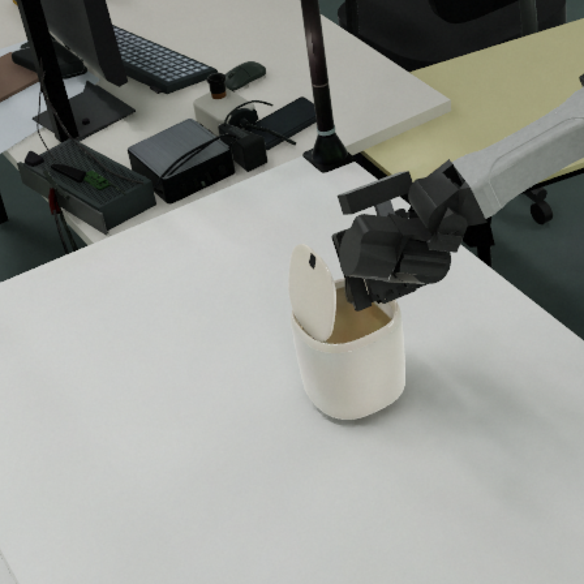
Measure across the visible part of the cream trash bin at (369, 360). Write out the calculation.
Real span ≈ 13.9 cm
Opposite edges: (293, 334), (402, 325)
Span in pixels = √((402 − 293)² + (334 − 325)²) = 109 px
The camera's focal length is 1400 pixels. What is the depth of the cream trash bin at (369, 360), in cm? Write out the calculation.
Distance from the camera = focal length × real span ÷ span in pixels = 1400 × 13.9 ÷ 109 = 178.5 cm
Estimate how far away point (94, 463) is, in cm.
182.5
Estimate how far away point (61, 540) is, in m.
1.721
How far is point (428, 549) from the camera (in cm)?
163.5
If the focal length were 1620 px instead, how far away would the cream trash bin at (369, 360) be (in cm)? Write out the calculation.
Distance from the camera = focal length × real span ÷ span in pixels = 1620 × 13.9 ÷ 109 = 206.6 cm
